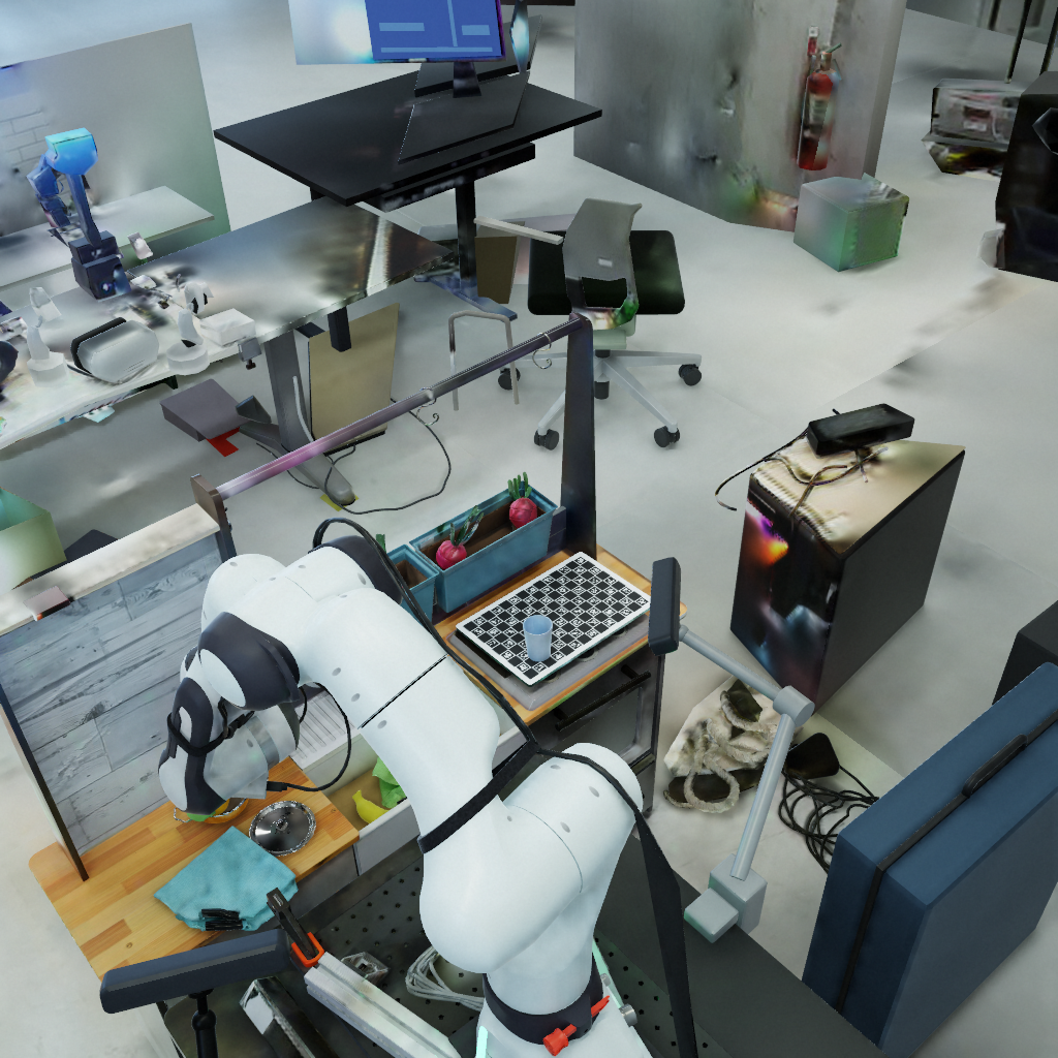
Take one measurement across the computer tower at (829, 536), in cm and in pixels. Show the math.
Physical size ≈ 62.7 cm
Endpoints: (733, 633), (924, 442)
Apparent size = sqrt((924 - 733)^2 + (633 - 442)^2) = 270 px
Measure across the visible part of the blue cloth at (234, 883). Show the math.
Physical size ≈ 14.6 cm
Endpoints: (191, 927), (267, 851)
Apparent size = sqrt((267 - 191)^2 + (927 - 851)^2) = 107 px
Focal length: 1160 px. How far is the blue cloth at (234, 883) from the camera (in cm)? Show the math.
Distance from the camera = focal length * physical size / apparent size = 1160 * 14.6 / 107 = 158.3 cm
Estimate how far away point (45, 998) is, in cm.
214.2
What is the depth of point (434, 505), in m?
3.254
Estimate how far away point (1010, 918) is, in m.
1.981
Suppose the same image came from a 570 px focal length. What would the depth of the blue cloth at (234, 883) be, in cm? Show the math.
Distance from the camera = focal length * physical size / apparent size = 570 * 14.6 / 107 = 77.8 cm
